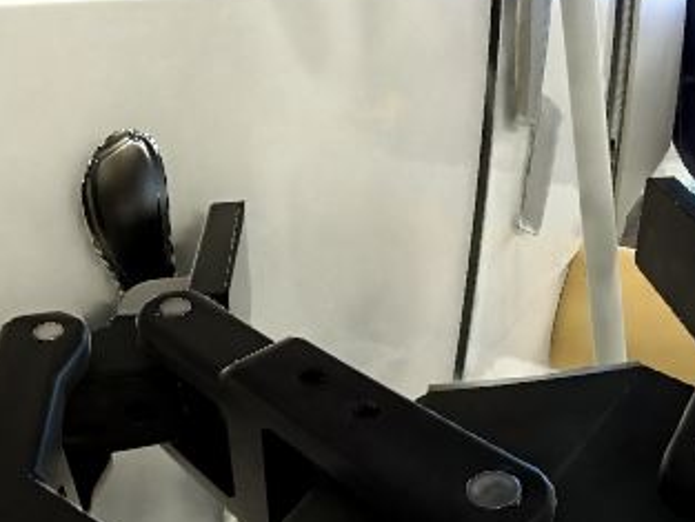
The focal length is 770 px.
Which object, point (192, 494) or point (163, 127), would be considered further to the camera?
point (192, 494)

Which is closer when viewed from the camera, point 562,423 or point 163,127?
point 562,423

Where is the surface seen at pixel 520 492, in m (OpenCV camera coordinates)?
(0.017, 0.023, 0.073)

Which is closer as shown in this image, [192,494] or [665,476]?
[665,476]

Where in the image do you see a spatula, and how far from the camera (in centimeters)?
(134, 209), 13.5 centimeters

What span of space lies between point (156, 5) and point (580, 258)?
0.414 m

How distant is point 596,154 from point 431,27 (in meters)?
0.083

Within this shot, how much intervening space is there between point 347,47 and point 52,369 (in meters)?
0.122

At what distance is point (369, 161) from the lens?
0.703 feet

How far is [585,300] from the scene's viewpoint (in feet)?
1.573

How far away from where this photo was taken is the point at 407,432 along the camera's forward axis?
82mm

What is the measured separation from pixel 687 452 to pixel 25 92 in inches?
4.07

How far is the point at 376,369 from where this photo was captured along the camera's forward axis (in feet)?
0.837

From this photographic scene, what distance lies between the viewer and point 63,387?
0.319 feet

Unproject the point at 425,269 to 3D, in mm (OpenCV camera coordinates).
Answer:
(27, 3, 271)

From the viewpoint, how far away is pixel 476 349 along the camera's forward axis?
1.098 feet

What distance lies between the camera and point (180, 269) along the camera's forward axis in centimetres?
15.5

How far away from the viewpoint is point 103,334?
0.114 metres

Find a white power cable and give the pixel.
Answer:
[580,18]
